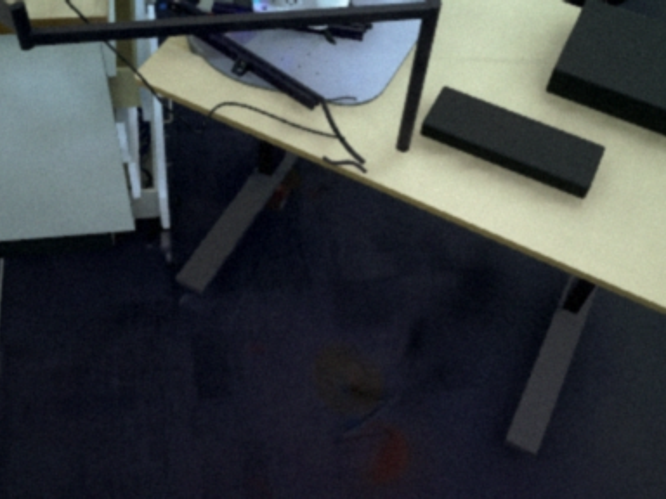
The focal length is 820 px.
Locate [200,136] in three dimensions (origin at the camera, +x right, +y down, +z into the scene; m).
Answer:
(-0.422, -0.361, 2.604)

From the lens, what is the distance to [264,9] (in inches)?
67.30

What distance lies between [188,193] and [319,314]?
567mm

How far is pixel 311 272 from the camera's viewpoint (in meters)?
2.352

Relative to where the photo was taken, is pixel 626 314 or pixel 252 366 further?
pixel 626 314

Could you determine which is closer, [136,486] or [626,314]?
[136,486]

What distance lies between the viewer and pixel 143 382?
2.117 m

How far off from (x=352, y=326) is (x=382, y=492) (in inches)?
18.31

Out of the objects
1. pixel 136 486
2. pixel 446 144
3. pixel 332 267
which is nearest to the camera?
pixel 446 144

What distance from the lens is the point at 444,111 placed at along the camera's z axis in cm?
156.9

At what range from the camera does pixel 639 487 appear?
2079mm

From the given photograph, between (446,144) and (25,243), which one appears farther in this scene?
(25,243)

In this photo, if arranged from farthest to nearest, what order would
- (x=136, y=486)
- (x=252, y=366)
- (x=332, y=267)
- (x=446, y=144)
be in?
(x=332, y=267) > (x=252, y=366) > (x=136, y=486) > (x=446, y=144)

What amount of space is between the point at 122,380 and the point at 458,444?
2.887ft

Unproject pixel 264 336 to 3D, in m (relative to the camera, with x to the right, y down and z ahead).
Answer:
(-0.186, 0.237, 2.222)

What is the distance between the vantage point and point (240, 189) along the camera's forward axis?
249.8cm

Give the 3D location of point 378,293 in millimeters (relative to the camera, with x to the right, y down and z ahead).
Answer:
(130, 126, 2333)

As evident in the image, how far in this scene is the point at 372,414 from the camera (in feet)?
6.968

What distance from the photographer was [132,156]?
2.024m

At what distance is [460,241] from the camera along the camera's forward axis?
246.3 cm

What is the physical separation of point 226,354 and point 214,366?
1.85 inches

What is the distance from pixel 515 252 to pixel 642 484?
73.5cm

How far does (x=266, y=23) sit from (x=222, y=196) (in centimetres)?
134.7
